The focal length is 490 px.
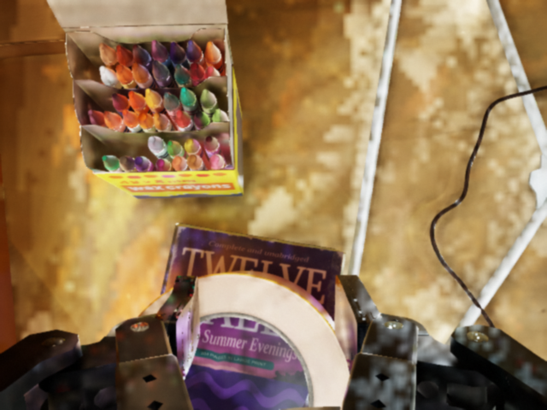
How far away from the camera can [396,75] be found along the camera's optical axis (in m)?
0.344

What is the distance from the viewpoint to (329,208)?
0.330 meters

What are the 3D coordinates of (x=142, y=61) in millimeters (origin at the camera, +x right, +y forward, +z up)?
(-62, 232, 68)

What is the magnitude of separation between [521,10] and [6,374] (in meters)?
0.385

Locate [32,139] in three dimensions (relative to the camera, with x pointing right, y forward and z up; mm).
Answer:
(-164, 334, 45)

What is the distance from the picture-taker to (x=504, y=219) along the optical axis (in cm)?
33.1

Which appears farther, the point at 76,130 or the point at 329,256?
the point at 76,130

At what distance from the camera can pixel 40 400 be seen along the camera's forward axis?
117 mm

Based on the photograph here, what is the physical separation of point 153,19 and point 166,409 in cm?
17.7

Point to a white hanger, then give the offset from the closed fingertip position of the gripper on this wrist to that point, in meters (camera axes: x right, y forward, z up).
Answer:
(361, 217), offset (0.060, 0.154, 0.025)

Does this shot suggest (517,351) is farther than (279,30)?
No

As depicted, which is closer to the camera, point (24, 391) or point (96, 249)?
point (24, 391)

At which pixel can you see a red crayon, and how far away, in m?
[185,119], 0.238 m

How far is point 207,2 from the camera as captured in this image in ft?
0.669

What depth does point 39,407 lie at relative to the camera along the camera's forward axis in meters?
0.117

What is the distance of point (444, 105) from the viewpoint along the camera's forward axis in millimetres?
341

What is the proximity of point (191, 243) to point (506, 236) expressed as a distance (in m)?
0.209

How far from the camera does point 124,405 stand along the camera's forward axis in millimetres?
82

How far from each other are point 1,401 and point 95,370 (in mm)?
21
